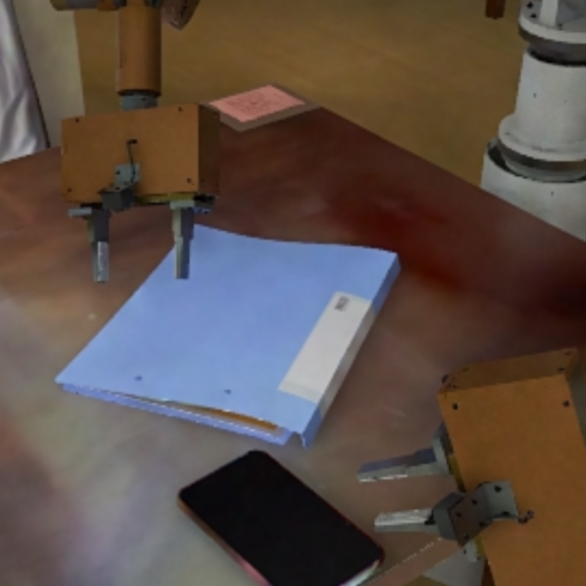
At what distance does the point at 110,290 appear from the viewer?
1.082 meters

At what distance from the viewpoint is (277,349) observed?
962 millimetres

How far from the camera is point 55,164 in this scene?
4.339 feet

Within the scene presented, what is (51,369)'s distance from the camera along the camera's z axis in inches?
38.13

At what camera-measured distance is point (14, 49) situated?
6.157 ft

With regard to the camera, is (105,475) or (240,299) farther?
(240,299)

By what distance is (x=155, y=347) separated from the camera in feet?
3.213

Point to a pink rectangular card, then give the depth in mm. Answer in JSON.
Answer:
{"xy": [251, 112], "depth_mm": 1463}

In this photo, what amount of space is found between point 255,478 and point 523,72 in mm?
705

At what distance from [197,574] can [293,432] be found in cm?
17.7

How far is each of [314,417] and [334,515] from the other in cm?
11.7

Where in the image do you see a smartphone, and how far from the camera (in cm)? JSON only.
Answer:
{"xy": [330, 550], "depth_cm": 77.2}

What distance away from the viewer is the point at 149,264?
3.696ft

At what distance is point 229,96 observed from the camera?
4.942 feet

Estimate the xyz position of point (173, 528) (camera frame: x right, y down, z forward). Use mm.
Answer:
(-93, 183, 802)

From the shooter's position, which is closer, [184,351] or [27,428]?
[27,428]

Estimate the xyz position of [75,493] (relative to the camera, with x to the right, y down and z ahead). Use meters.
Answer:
(-0.175, 0.161, 0.832)

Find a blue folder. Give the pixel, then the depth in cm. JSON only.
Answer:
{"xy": [177, 353], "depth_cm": 96.6}

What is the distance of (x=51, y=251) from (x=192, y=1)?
0.416 m

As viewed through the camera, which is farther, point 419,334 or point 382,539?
point 419,334
